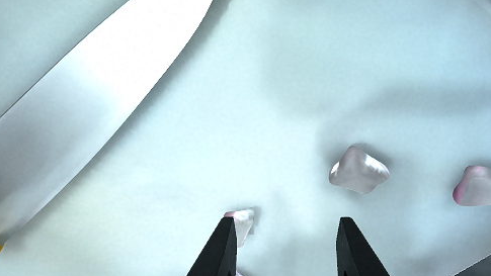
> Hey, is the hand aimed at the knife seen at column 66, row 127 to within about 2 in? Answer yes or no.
No.
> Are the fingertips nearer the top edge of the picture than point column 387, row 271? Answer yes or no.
Yes.
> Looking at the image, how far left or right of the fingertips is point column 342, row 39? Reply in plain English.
Probably 0.8 in to the right.
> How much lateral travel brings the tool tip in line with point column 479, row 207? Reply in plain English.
From here, 3.9 in to the right.
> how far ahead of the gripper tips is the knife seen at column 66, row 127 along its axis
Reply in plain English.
Approx. 1.6 in.
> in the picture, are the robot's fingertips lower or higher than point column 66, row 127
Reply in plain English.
The robot's fingertips are lower in the picture.
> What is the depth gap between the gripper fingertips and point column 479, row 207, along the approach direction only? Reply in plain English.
About 2.1 in, forward only.
